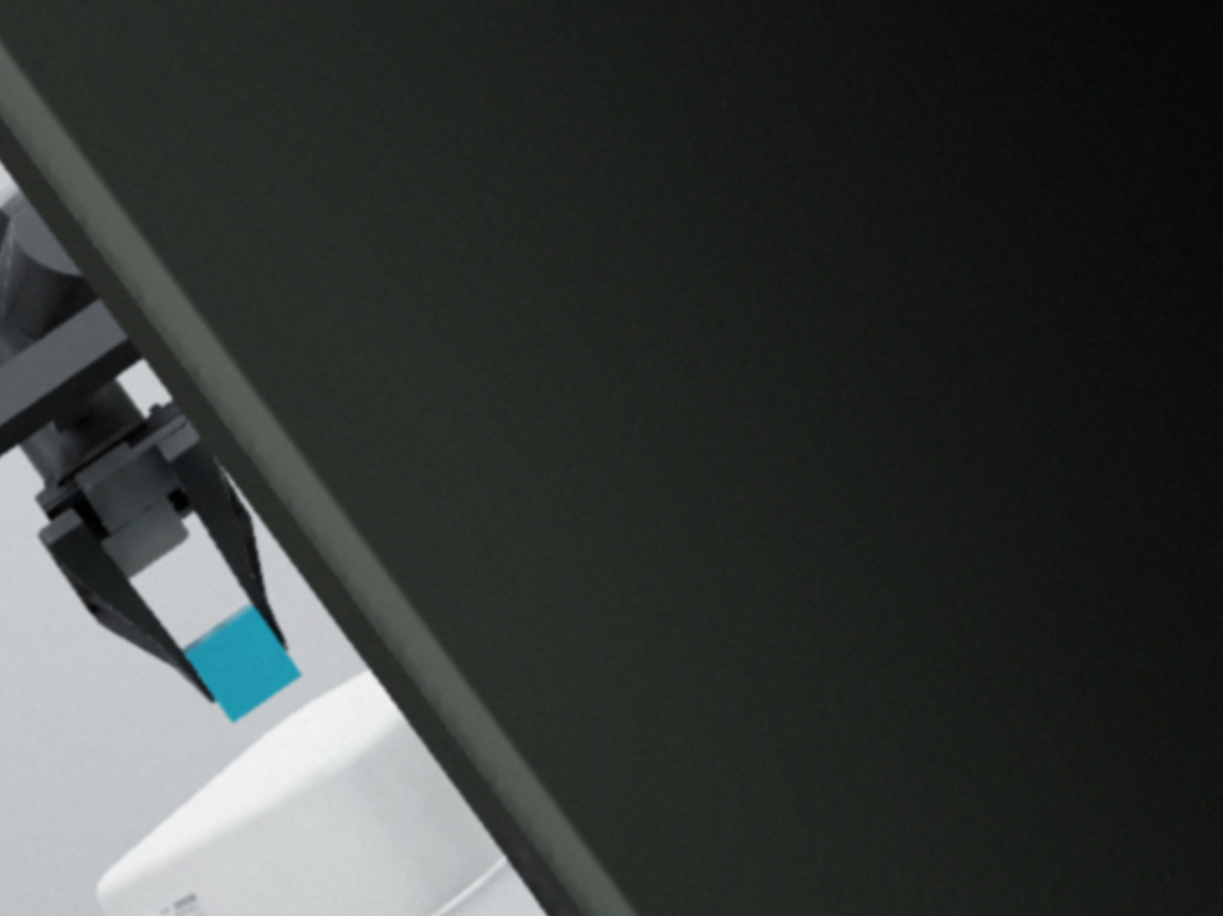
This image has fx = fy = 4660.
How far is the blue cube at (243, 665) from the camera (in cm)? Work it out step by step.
Physical size ≈ 4.4 cm
Edge pixels: (215, 625), (266, 699)
Apparent size = √((266 - 215)² + (699 - 625)²) = 90 px
Depth = focal length × physical size / apparent size = 4660 × 4.4 / 90 = 227.8 cm
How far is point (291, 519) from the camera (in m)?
0.915
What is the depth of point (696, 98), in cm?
103.9
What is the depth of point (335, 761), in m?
2.219
